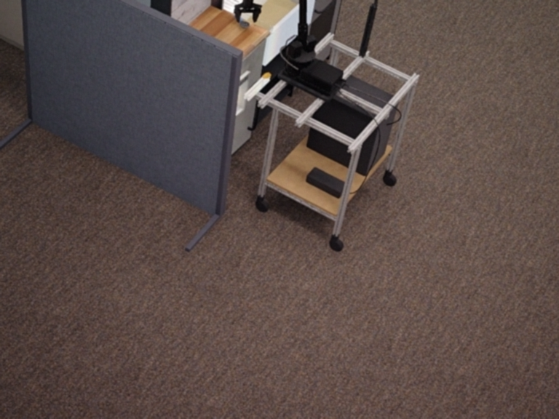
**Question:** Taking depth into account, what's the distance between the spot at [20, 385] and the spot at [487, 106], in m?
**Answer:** 2.30 meters.

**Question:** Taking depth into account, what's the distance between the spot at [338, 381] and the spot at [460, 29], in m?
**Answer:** 2.06 meters.

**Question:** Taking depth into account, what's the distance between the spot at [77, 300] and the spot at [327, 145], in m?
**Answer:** 1.05 meters.

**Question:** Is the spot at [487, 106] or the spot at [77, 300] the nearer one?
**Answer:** The spot at [77, 300].

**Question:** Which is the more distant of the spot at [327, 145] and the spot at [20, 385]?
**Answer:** The spot at [327, 145].

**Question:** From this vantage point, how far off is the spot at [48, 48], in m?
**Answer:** 4.33 meters.

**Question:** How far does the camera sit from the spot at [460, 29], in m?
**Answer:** 5.46 meters.

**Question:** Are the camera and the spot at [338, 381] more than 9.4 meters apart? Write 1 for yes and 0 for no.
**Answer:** 0

